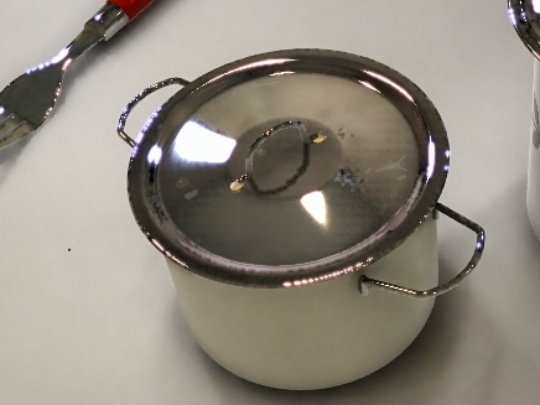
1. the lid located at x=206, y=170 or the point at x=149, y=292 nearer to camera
lid located at x=206, y=170
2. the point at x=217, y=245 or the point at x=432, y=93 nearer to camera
point at x=217, y=245
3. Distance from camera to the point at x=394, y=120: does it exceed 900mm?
no
